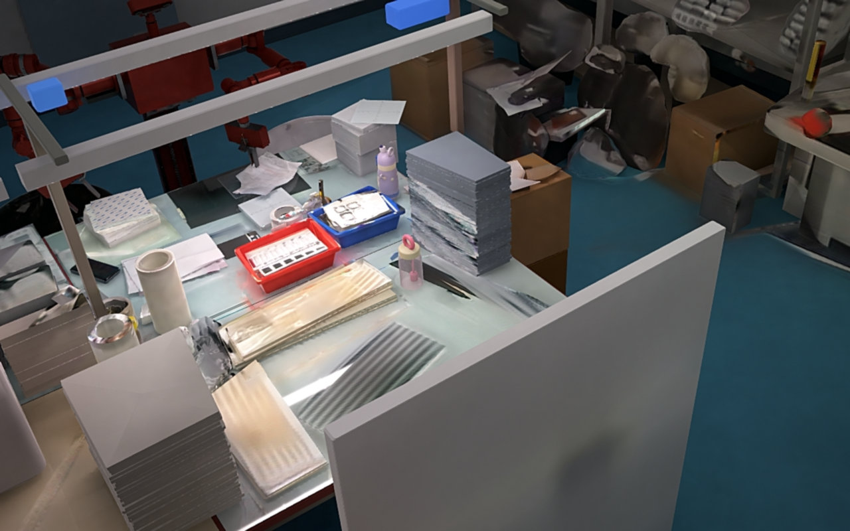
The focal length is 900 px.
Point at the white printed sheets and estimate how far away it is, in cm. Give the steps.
Location: (119, 204)
Endpoints: (95, 214), (145, 200)
Size in the image = sqrt((145 - 95)**2 + (214 - 200)**2) = 52 px
True size ~ 17.9 cm
Distance from the camera = focal length * true size / size in the image = 900 * 17.9 / 52 = 309.8 cm
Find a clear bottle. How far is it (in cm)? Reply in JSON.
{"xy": [411, 276], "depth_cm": 280.2}
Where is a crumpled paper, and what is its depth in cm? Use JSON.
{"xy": [255, 177], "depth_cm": 340.2}
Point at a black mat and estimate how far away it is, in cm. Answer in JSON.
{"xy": [208, 204], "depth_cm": 330.4}
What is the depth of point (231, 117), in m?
2.208
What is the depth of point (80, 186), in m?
3.811
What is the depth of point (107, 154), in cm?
206.9
